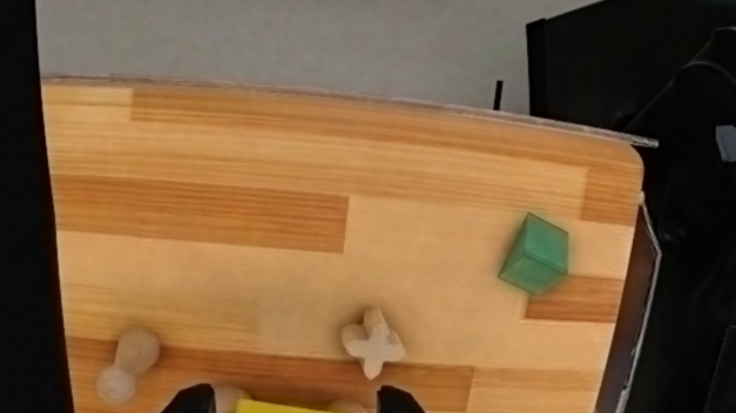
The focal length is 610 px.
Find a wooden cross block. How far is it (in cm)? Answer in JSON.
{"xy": [358, 340], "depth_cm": 30.6}
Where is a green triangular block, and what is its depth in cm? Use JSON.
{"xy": [525, 262], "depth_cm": 30.9}
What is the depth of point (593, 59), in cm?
62.5
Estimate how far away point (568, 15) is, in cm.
66.9
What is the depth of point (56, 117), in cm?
29.9
